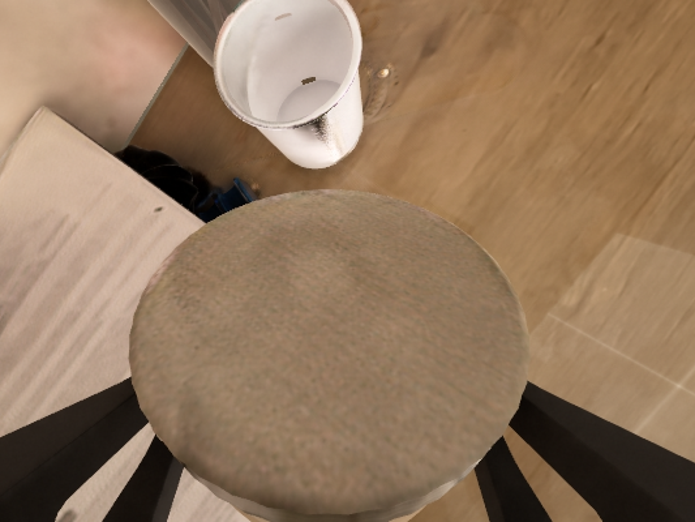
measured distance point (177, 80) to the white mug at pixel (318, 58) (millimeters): 151
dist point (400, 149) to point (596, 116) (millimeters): 141
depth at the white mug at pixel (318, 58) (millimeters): 240
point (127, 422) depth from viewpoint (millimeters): 66
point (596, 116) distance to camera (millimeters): 251
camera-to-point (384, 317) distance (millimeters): 72
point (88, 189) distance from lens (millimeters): 203
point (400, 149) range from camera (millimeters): 268
